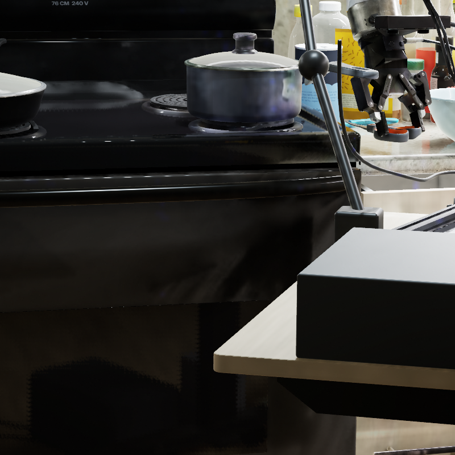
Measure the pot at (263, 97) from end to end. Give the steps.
Physical size ~ 18.3 cm
Edge pixels: (187, 93), (301, 96)
Apparent size = sqrt((301 - 187)**2 + (96 - 93)**2) = 114 px
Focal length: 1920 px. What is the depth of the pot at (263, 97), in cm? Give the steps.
Depth = focal length * physical size / apparent size = 1920 * 18.3 / 114 = 308.2 cm
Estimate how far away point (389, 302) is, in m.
1.956
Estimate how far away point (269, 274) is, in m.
3.001
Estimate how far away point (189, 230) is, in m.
2.950
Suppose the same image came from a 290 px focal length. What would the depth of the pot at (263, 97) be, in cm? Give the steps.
Depth = focal length * physical size / apparent size = 290 * 18.3 / 114 = 46.6 cm
